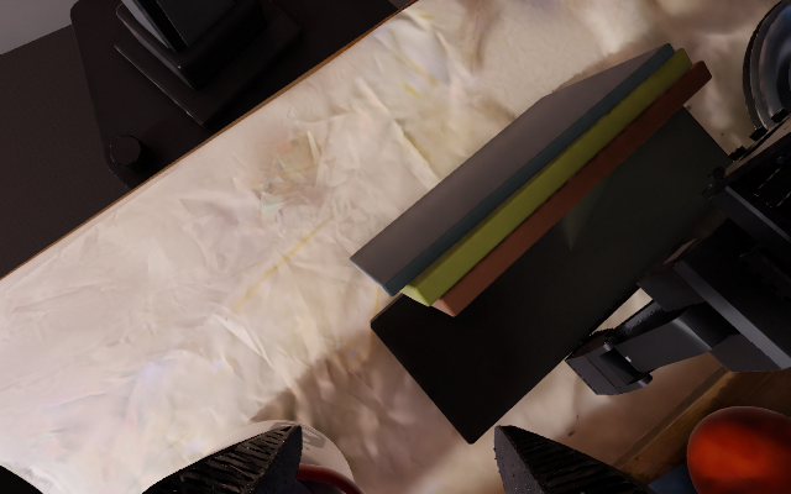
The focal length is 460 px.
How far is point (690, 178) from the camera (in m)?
0.323
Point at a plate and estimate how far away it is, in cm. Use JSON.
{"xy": [757, 126], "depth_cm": 35.3}
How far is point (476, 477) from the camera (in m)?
0.344
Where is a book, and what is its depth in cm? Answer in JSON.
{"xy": [507, 153], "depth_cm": 28.7}
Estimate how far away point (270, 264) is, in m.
0.352
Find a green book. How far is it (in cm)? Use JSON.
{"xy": [430, 284], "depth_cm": 22.0}
